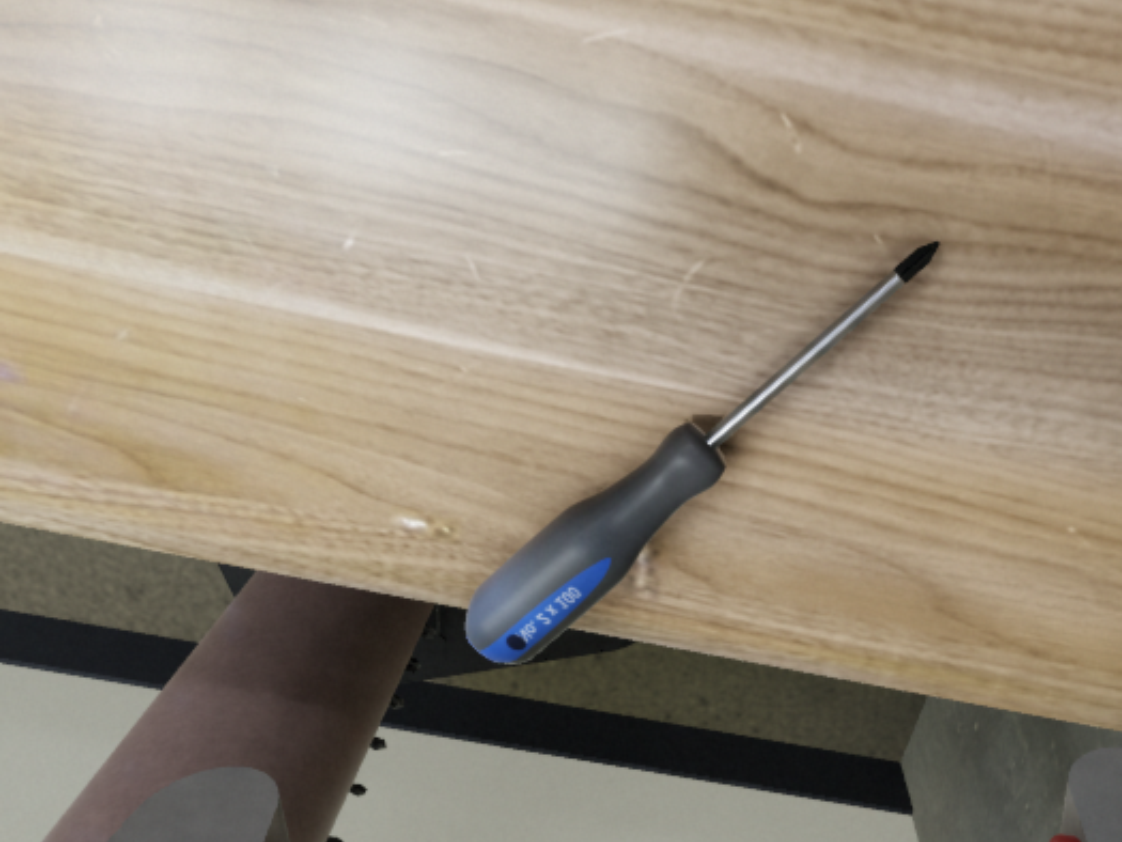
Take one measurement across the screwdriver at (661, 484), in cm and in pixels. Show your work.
True size: about 20.8 cm
Opposite edges: (474, 649), (940, 241)
Size in pixels = sqrt((940 - 474)^2 + (649 - 241)^2) = 619 px
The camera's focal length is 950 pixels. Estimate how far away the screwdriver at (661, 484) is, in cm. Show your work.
Distance = focal length * true size / size in pixels = 950 * 20.8 / 619 = 31.9 cm
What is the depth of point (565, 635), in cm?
114.1
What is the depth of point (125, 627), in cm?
145.5
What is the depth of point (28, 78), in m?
0.29
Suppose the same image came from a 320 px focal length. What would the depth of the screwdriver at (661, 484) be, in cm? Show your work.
Distance = focal length * true size / size in pixels = 320 * 20.8 / 619 = 10.8 cm
